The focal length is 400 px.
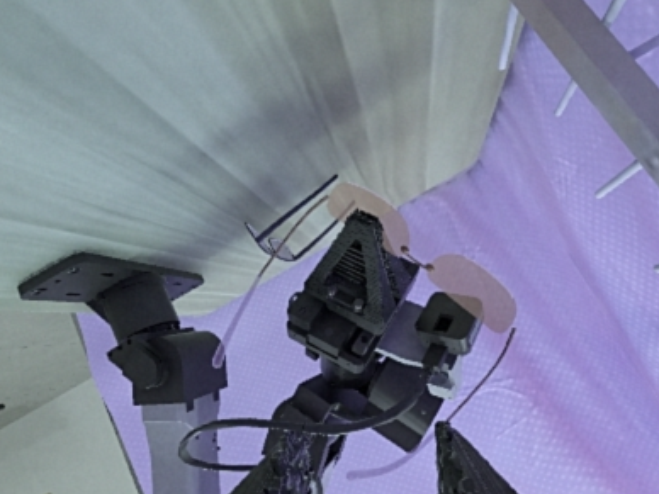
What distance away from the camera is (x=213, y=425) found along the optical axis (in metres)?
0.30

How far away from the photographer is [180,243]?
0.48 metres

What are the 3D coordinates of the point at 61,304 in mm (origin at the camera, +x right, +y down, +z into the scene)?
(-283, 64, 485)

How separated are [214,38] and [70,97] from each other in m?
0.09

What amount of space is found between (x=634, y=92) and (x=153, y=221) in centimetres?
39.5

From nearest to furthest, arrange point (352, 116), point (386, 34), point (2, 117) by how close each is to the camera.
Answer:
point (2, 117) < point (386, 34) < point (352, 116)

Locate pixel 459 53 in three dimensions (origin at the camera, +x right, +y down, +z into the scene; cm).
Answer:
(12.9, -18.7, 37.3)

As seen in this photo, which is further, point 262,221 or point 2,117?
point 262,221

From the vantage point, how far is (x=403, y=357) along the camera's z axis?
0.29 m

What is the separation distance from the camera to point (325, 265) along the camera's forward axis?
27.8cm

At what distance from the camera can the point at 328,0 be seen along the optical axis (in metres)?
0.26

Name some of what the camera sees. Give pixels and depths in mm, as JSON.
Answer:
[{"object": "tinted glasses", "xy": [496, 313], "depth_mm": 218}]

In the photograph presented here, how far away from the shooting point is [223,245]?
0.53 metres

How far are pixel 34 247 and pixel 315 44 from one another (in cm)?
28.1

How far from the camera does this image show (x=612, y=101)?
0.18 meters

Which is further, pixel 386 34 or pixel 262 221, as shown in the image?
pixel 262 221

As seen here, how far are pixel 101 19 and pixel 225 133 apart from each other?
0.12m

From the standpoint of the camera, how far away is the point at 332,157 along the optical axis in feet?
1.47
